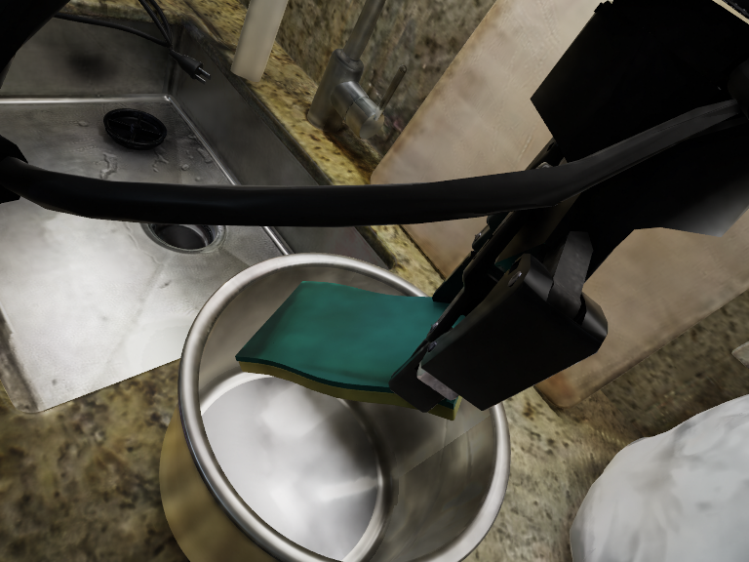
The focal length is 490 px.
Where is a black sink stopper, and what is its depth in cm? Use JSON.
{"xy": [123, 125], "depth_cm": 71.8}
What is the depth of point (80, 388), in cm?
48.3
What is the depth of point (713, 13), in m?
0.110
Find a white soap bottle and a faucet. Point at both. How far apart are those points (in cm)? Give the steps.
White soap bottle: pixel (257, 32), depth ≈ 64.5 cm
Faucet: pixel (335, 103), depth ≈ 65.5 cm
Gap in the image plane ≈ 13.6 cm
Depth gap = 65.5 − 64.5 = 1.0 cm
Straight-line distance = √(gap in the image plane² + depth gap²) = √(13.6² + 1.0²) = 13.6 cm
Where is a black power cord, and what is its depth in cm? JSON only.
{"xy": [194, 67], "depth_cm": 65.4}
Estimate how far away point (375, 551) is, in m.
0.350
